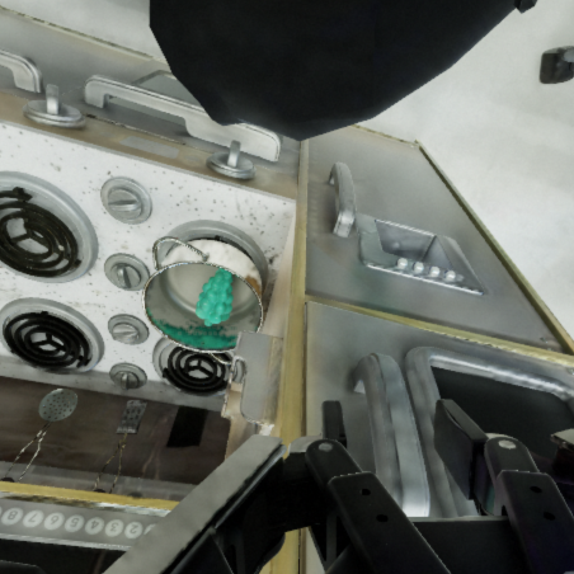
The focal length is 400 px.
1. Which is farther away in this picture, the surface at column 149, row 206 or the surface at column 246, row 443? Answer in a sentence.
The surface at column 149, row 206 is deeper.
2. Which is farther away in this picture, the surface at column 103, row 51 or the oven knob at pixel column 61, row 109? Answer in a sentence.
The surface at column 103, row 51 is deeper.
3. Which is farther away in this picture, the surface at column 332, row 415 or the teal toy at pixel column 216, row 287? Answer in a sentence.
The teal toy at pixel column 216, row 287 is deeper.
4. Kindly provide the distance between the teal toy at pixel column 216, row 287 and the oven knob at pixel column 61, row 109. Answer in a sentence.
My estimate is 25 centimetres.
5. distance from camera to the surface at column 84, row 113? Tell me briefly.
Maybe 52 centimetres.
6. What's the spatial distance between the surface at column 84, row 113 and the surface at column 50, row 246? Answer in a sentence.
My estimate is 16 centimetres.
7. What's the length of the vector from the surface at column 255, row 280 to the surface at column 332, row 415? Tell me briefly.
~32 centimetres
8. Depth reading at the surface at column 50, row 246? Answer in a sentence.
That's 49 centimetres.
